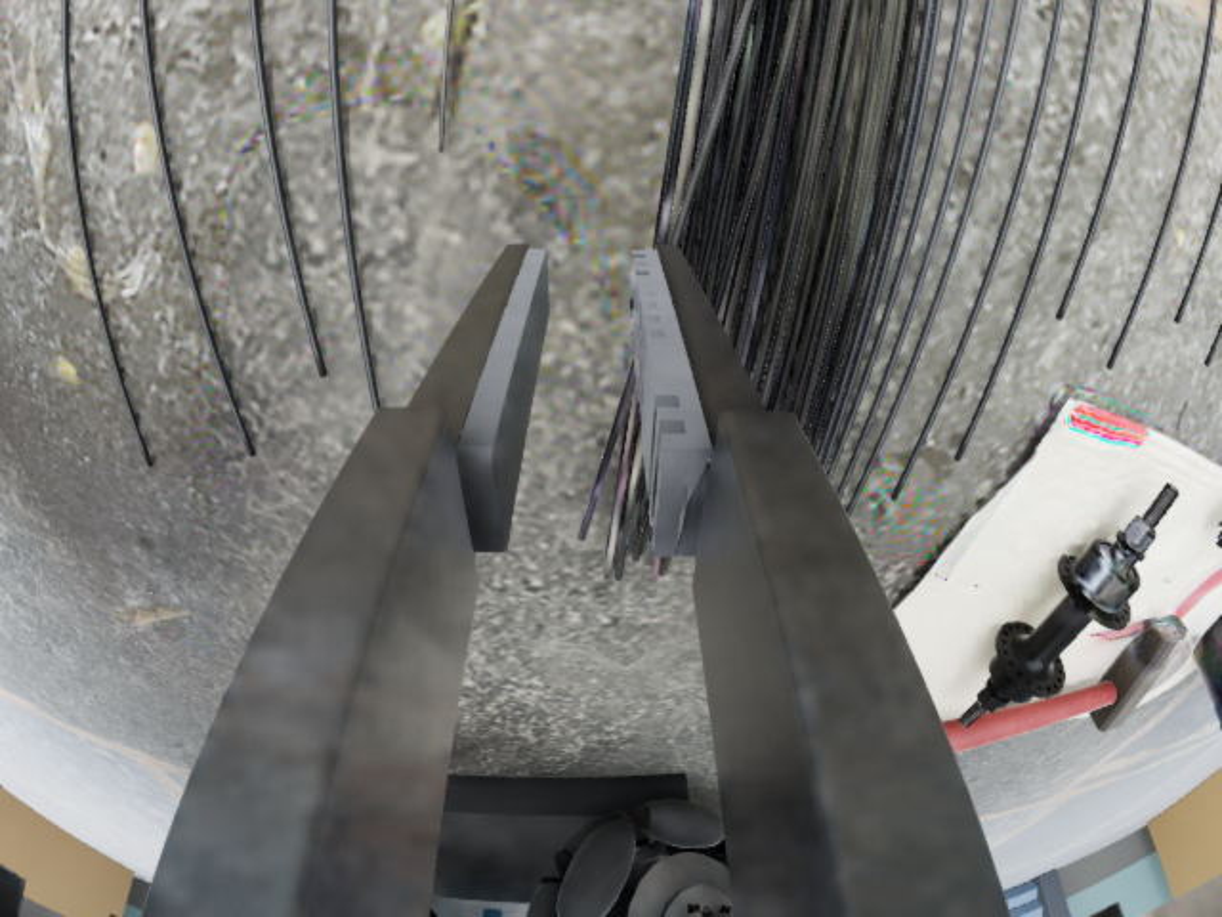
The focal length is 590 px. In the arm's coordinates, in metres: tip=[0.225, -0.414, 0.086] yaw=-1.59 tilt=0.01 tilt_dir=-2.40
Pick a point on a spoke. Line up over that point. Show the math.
Spoke: at (191, 272)
Where the gripper would land: (593, 218)
Gap right in the picture ≈ -0.106 m
Gap up in the picture ≈ -0.005 m
Picture right, in the arm's axes = (cos(yaw), sin(yaw)) = (cos(-1.59), sin(-1.59)) = (-0.019, -1.000)
Picture up, in the arm's axes = (-sin(yaw), cos(yaw)) = (1.000, -0.019)
Move = gap right · picture right + gap up · picture up = -0.106 · (-0.019, -1.000) + (-0.005) · (1.000, -0.019) = (-0.003, 0.106) m
Target = tip + move = (0.225, -0.414) + (-0.003, 0.106) = (0.222, -0.308) m
Distance to move = √((-0.003)² + 0.106²) = 0.106 m
Lined up already (within 0.02 m)? 0.106 ≥ 0.02, so no
